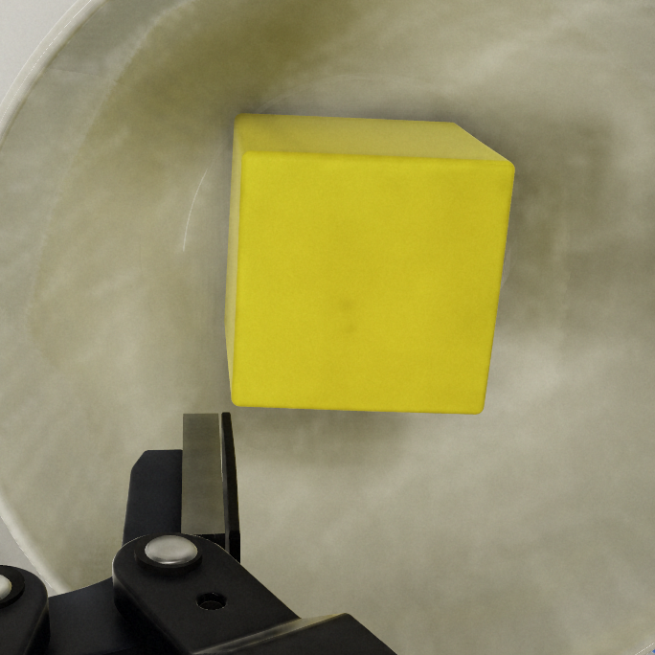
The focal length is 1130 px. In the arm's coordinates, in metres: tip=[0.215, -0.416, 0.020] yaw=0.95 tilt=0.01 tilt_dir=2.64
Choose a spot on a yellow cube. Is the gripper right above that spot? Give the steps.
Yellow cube: pixel (398, 249)
Spot straight below the gripper: (384, 352)
Offset right in the image: about 0.002 m
Offset up in the image: about 0.020 m
Image right, in the arm's axes = (cos(yaw), sin(yaw)) = (cos(0.95), sin(0.95)) = (0.582, 0.813)
Image up, in the arm's axes = (-sin(yaw), cos(yaw)) = (-0.813, 0.582)
Move = offset right * image right + offset up * image up = 0.002 * (0.582, 0.813) + 0.020 * (-0.813, 0.582) = (-0.015, 0.013) m
New position = tip + move = (0.215, -0.416) + (-0.015, 0.013) = (0.200, -0.403) m
Length of the move = sqrt((-0.015)^2 + 0.013^2) = 0.01985 m
Lined up (within 0.02 m)? 0.01985 < 0.02, so yes
